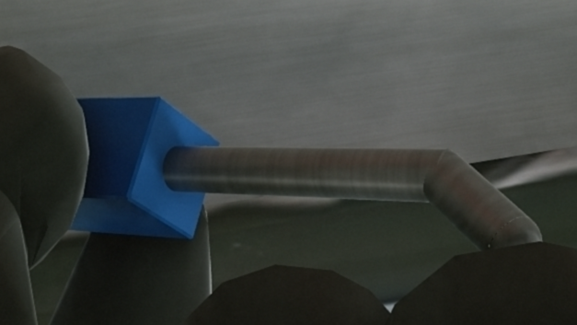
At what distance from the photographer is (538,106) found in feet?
1.479

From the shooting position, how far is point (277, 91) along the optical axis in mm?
411

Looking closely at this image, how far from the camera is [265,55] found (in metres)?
0.394

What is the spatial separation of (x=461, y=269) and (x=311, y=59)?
0.330 meters

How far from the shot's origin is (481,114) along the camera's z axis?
448mm

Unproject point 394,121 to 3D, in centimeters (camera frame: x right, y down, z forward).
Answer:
(4.3, -1.7, 44.0)

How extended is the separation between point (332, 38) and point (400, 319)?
32.4 cm

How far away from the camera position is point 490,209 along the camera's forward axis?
3.62 inches

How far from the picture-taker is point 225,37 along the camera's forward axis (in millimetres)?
382

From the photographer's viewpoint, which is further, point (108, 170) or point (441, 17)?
point (441, 17)

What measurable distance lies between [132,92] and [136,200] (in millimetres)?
289

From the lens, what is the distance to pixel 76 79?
1.261 ft

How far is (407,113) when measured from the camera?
437mm

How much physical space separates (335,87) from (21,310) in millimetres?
348

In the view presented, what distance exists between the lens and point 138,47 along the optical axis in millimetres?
378

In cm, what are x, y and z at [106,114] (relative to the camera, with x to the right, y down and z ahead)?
(-2.0, -0.5, 11.7)

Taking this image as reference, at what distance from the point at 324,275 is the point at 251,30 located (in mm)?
303

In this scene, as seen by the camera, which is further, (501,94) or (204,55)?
(501,94)

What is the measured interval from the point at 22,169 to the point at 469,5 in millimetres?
321

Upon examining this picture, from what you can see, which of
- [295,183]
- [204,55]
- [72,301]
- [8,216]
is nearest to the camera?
[8,216]

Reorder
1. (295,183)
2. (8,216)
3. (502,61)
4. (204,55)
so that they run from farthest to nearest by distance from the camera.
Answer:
(502,61), (204,55), (295,183), (8,216)

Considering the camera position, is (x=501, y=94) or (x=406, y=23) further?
(x=501, y=94)

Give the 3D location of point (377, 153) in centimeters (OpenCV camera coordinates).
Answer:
(0.8, -0.1, 10.1)
